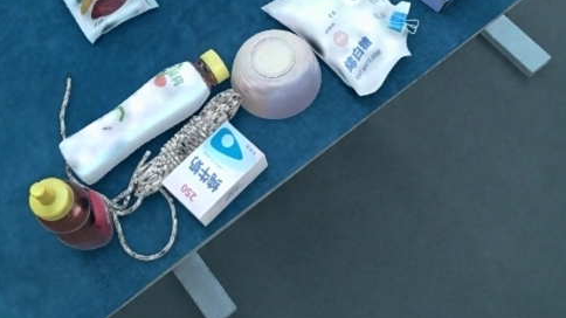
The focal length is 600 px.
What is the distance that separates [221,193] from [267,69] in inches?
6.19

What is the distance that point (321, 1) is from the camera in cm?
75.7

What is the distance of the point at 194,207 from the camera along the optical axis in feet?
2.231

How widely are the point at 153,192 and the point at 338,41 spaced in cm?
28.9

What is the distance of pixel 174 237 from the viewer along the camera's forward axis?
0.708 meters

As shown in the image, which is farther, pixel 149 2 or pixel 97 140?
pixel 149 2

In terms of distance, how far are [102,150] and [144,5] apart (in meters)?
0.225

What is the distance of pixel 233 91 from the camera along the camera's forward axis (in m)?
0.734

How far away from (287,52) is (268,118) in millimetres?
87

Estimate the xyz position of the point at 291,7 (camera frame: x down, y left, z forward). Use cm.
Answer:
(-19.4, -1.1, 77.1)

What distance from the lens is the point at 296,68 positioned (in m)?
0.717

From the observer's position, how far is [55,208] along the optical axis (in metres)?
0.587

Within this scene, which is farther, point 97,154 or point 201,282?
point 201,282

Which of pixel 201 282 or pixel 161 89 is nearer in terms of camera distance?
pixel 161 89

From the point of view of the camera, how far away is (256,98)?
2.386 ft

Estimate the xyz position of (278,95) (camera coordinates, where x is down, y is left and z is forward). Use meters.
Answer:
(-0.076, 0.005, 0.719)

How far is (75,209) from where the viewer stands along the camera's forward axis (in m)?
0.608
